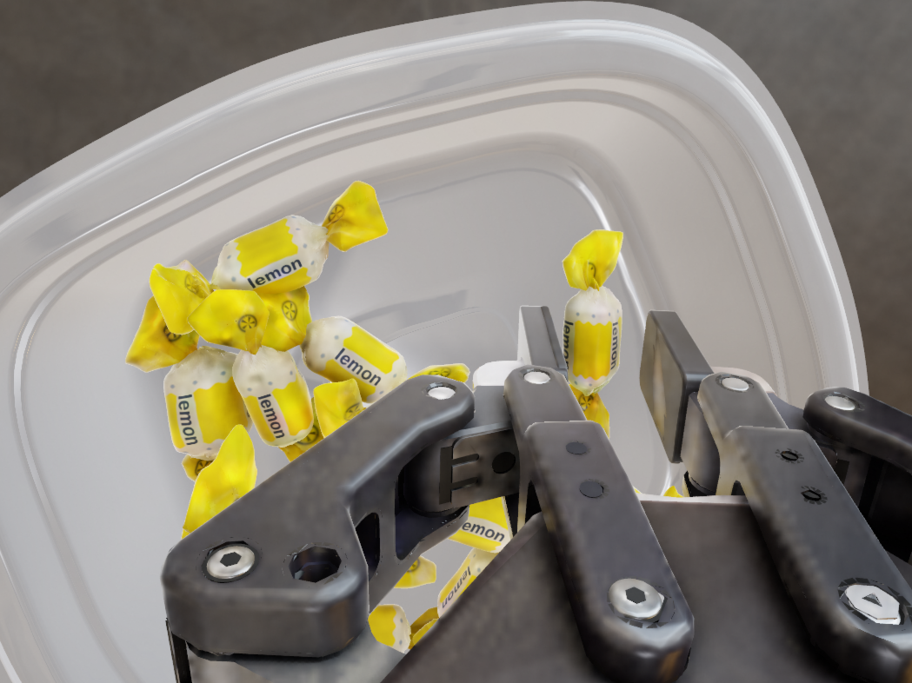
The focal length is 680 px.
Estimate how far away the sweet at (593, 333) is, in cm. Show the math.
Physical size ≈ 1.5 cm
Edge pixels: (562, 333), (621, 334)
Apparent size = √((621 − 562)² + (334 − 333)²) = 59 px
Distance = focal length × physical size ÷ apparent size = 680 × 1.5 ÷ 59 = 17.3 cm
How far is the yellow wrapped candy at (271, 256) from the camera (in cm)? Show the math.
Physical size ≈ 5.1 cm
Edge pixels: (158, 305), (381, 211)
Apparent size = √((381 − 158)² + (305 − 211)²) = 242 px
Distance = focal length × physical size ÷ apparent size = 680 × 5.1 ÷ 242 = 14.3 cm
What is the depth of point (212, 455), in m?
0.161
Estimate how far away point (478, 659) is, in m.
0.071
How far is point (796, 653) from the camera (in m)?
0.074
